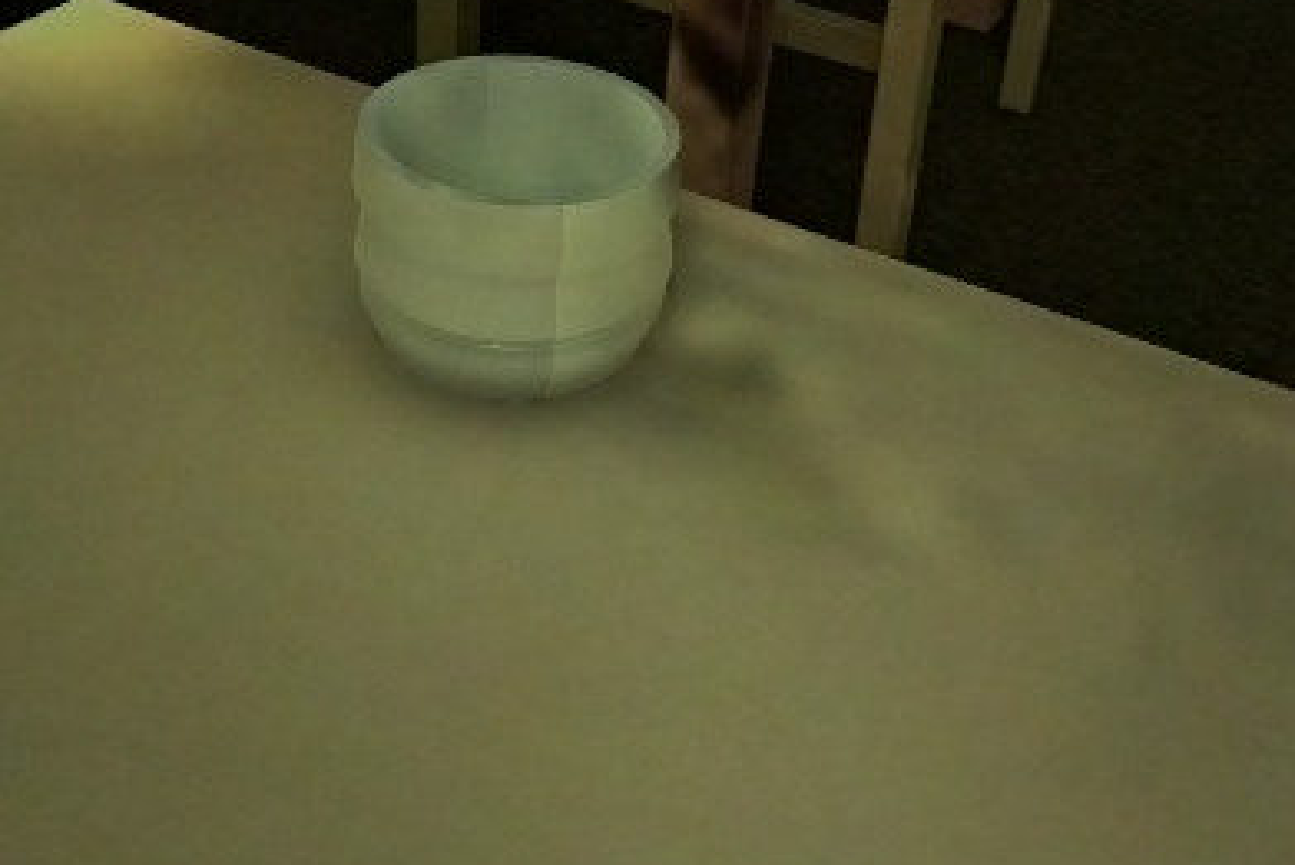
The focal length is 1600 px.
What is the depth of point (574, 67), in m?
0.334
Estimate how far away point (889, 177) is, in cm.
112.8
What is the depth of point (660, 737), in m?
0.244
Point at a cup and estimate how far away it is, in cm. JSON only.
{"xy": [571, 157], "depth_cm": 34.4}
